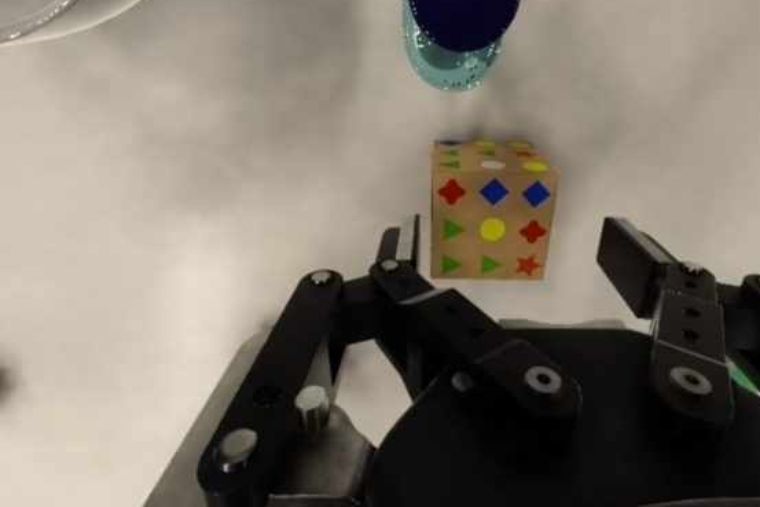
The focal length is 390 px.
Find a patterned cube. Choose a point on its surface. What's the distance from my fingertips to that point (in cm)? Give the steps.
Where the fingertips would meet: at (506, 229), depth ≈ 17.0 cm
Patterned cube: at (514, 206), depth ≈ 17.0 cm
Ahead = object depth − fingertip depth = 17.0 − 17.0 = 0.0 cm
Right of the fingertips ≈ 0.4 cm
Down from the fingertips ≈ -1.0 cm
Total distance = √(ahead² + right² + down²) = √(0.0² + 0.4² + (-1.0)²) = 1.1 cm
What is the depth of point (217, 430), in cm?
6.8
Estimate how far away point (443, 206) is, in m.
0.170
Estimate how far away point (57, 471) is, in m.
0.317
